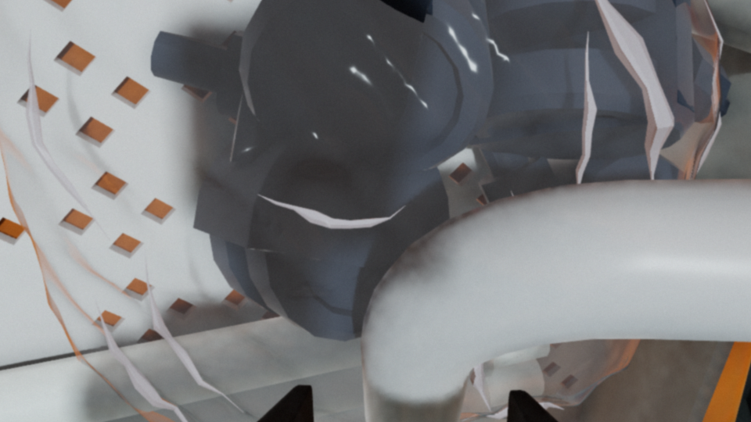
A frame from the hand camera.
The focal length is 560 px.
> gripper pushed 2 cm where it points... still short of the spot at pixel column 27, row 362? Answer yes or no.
yes
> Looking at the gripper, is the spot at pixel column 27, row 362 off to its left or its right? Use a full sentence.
To line up with the spot at pixel column 27, row 362, the gripper must shift left.
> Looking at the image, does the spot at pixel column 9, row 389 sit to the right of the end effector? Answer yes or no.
no
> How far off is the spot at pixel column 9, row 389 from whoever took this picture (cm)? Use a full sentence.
Relative to the camera, the spot at pixel column 9, row 389 sits at a depth of 13.4 cm.
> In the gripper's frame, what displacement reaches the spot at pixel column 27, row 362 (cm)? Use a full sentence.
The fingertips will meet the spot at pixel column 27, row 362 after a gripper-frame move of 9.9 cm left, 1.5 cm down and 3.2 cm forward.
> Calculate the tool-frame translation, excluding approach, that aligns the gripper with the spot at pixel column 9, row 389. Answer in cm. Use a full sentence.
The alignment correction needed for the spot at pixel column 9, row 389 in the gripper frame is 9.5 cm left and 1.4 cm down.
